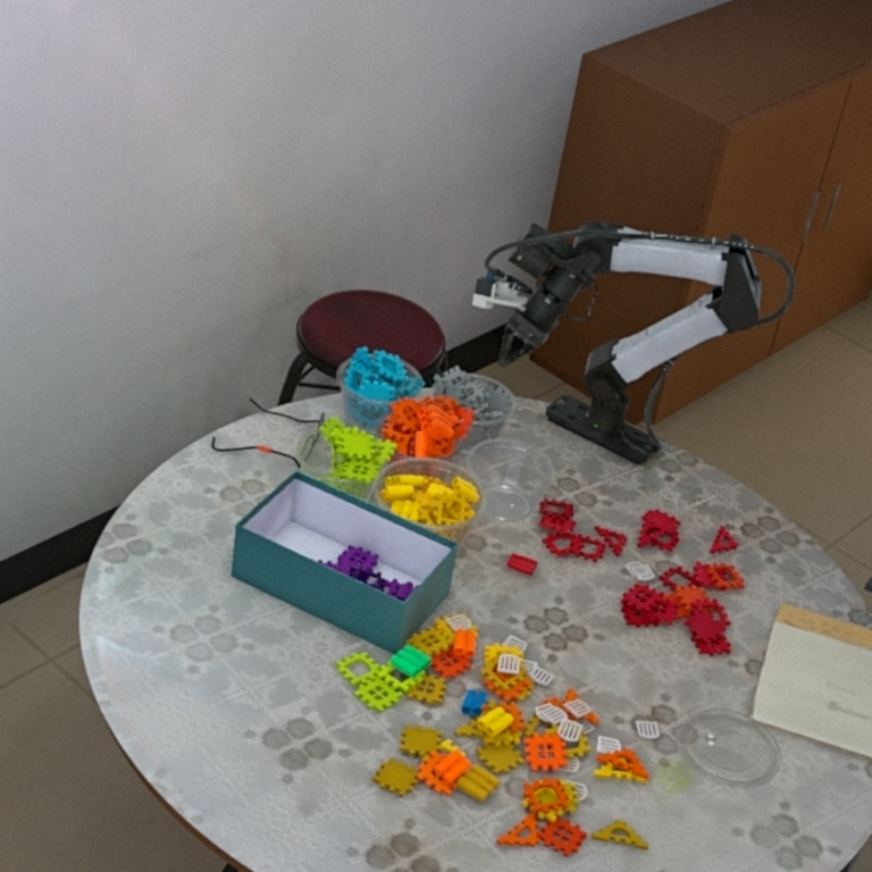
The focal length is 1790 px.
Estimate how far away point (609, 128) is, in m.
4.076
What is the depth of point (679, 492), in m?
2.945
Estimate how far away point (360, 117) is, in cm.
365.0
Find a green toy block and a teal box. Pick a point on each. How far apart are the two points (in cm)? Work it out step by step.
Green toy block: at (417, 660), depth ≈ 248.7 cm
Teal box: at (284, 520), depth ≈ 271.4 cm
Offset in the image plane ≈ 27.5 cm
Depth offset = 271.4 - 248.7 = 22.7 cm
Total distance = √(offset in the image plane² + depth offset²) = √(27.5² + 22.7²) = 35.7 cm
